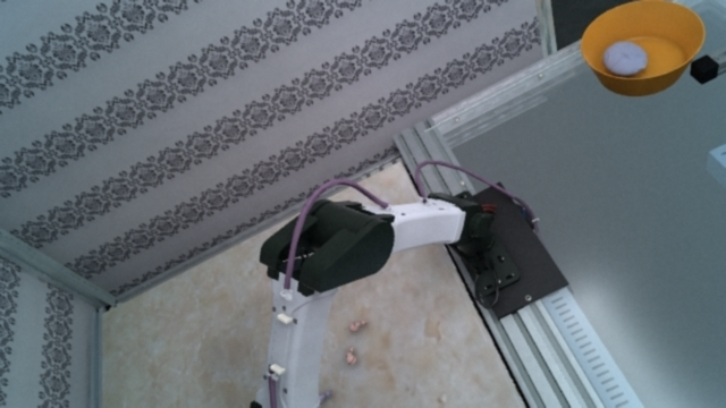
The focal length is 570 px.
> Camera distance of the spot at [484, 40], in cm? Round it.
approx. 107 centimetres
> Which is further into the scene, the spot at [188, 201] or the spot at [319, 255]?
the spot at [188, 201]
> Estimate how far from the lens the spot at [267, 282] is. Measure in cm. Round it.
approx. 108 centimetres
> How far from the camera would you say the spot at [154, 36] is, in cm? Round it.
approx. 87 centimetres
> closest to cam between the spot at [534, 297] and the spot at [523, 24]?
the spot at [534, 297]
